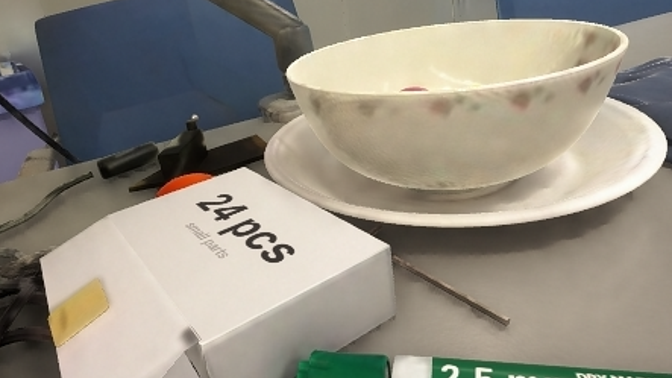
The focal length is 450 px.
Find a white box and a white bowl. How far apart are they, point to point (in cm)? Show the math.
White box: pixel (246, 252), depth ≈ 17.4 cm
White bowl: pixel (502, 116), depth ≈ 18.2 cm
Offset in the image plane ≈ 11.7 cm
Depth offset = 18.2 - 17.4 = 0.8 cm
Straight-line distance = √(offset in the image plane² + depth offset²) = √(11.7² + 0.8²) = 11.7 cm
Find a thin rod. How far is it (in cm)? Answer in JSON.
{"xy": [458, 295], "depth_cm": 17.6}
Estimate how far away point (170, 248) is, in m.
0.185
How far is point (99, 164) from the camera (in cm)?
35.1
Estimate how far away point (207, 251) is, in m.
0.179
